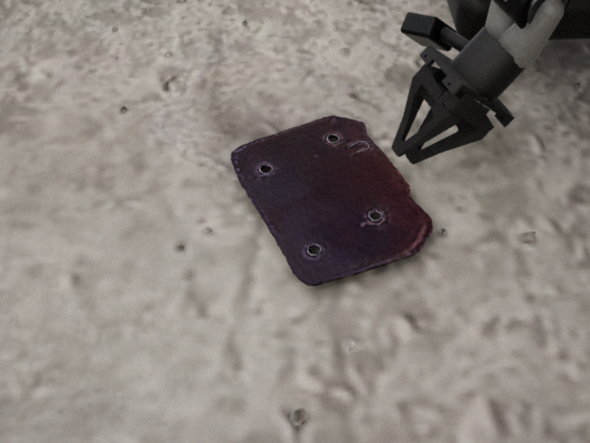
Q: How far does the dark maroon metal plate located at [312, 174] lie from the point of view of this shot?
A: 0.934 m
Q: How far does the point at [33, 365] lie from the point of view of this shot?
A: 0.790 m
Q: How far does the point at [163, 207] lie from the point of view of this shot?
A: 0.916 m
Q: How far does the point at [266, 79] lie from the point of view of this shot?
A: 1.051 m
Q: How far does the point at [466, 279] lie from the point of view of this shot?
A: 0.856 m
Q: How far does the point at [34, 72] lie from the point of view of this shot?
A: 1.058 m
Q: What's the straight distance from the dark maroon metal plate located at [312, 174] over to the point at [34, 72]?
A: 0.362 m
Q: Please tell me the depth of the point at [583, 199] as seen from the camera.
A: 0.925 m
